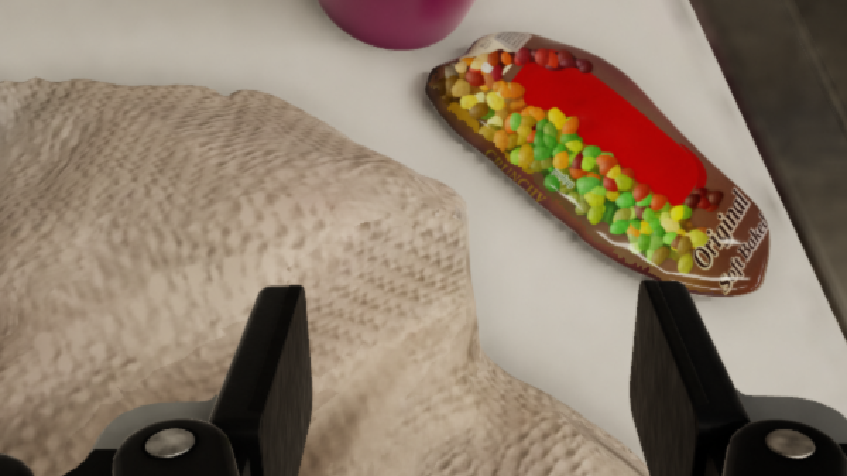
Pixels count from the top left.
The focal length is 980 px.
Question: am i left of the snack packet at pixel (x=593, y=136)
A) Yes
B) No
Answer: A)

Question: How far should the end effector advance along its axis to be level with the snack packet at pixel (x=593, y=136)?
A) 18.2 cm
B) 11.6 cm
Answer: A)

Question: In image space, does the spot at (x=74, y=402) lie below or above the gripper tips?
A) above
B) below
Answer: B)

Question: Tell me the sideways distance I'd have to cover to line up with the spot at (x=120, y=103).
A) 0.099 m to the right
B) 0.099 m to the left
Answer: B)

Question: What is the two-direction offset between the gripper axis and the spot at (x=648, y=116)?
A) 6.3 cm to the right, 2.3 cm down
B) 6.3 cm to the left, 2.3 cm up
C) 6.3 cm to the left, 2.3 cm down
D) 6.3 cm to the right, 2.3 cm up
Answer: A)

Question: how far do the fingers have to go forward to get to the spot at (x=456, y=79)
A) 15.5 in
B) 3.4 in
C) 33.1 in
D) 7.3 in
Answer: D)

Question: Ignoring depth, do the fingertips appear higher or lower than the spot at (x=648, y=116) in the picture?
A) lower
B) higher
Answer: A)

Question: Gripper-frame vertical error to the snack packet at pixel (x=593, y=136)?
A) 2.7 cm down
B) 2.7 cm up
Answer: A)

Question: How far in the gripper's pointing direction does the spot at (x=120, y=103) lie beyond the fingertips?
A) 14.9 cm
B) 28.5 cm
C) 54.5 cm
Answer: A)

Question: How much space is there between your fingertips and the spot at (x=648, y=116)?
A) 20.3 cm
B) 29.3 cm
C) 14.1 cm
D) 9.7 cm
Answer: A)

